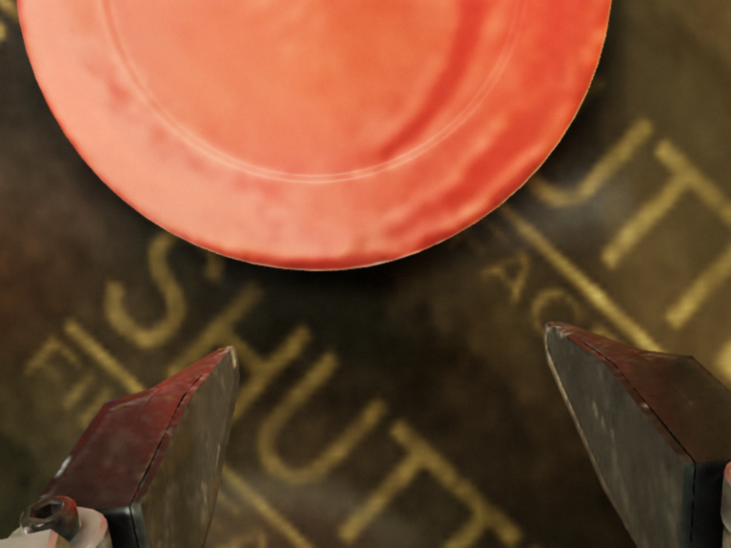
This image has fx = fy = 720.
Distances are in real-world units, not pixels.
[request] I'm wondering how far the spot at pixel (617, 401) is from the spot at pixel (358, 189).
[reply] 7.4 cm
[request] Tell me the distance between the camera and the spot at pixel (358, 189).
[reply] 15.2 cm
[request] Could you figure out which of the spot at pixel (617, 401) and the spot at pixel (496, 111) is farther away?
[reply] the spot at pixel (496, 111)
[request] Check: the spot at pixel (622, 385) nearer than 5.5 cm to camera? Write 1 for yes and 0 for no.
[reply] 0
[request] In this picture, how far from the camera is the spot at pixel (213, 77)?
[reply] 15.3 cm
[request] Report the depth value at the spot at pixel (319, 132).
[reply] 15.3 cm
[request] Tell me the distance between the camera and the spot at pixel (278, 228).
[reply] 15.2 cm
